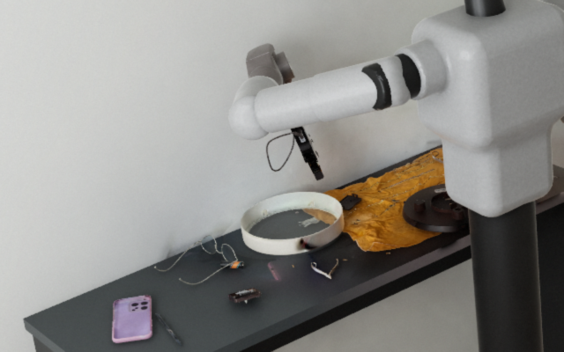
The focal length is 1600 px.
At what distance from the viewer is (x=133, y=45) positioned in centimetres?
324.2

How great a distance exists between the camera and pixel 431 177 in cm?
359.0

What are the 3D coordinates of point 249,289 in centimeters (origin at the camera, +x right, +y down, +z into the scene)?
(-6.4, 22.7, 321.3)

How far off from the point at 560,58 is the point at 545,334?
104.5 cm

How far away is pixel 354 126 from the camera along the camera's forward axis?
11.916ft

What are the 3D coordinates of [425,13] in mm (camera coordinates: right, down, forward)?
(327, -371, 3665)

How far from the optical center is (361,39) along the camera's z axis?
3.58 meters

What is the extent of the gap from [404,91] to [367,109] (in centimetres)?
7.9

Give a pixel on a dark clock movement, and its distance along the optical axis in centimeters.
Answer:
[240,296], 316.8 centimeters

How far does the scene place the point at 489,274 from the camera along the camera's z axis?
3.12 metres

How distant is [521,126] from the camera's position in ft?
9.64

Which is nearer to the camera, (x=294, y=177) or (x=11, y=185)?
(x=11, y=185)

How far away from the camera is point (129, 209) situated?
3341 mm

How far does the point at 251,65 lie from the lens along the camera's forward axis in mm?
3264

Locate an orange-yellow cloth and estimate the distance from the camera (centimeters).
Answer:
[392, 230], 339.8 centimeters

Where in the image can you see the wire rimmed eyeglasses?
(207, 240)

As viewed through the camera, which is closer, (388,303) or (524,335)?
(524,335)

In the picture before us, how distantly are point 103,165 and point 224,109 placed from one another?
30.2 centimetres

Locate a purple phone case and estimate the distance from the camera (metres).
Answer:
(131, 326), 3.151 metres

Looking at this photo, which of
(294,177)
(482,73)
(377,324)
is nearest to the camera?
(482,73)

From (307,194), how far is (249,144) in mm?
172
